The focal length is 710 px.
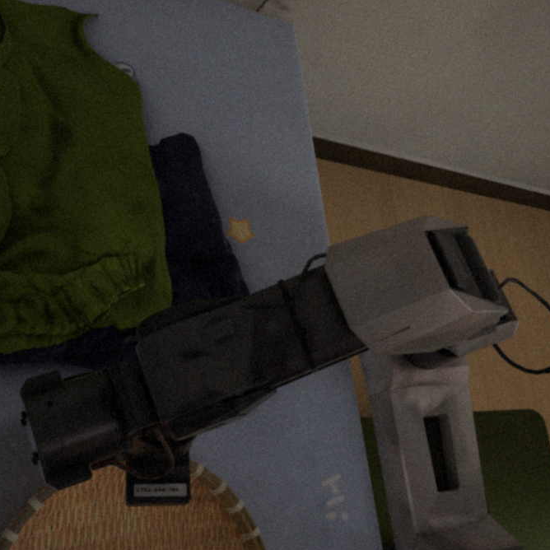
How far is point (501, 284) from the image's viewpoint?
699 mm

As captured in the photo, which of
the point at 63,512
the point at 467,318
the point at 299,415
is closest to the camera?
the point at 467,318

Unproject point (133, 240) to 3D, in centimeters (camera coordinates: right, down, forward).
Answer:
(-14.2, -3.5, 71.1)

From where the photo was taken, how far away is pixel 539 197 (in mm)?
2006

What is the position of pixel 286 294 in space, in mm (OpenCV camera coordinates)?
(7, 11, 414)

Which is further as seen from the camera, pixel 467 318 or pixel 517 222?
pixel 517 222

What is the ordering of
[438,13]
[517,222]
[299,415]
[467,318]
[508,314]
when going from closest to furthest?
[467,318]
[508,314]
[299,415]
[438,13]
[517,222]

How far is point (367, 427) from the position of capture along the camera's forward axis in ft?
3.597

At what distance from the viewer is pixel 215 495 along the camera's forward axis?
660mm

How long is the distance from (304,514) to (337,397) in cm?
14.7

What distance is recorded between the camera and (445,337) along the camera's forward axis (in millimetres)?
461

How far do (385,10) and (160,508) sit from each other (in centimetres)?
89.0

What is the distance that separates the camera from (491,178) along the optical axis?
185.6cm

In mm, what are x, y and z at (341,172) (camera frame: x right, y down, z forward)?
(156, -241, 1660)

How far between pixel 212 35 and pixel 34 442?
657mm

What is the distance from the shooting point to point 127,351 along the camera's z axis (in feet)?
2.304

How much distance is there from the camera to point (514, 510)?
121.4cm

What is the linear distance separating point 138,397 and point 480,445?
3.018ft

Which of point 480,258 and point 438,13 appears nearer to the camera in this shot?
point 480,258

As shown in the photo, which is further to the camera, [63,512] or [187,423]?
[63,512]

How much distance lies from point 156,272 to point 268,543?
308 mm

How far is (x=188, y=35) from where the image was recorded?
36.16 inches
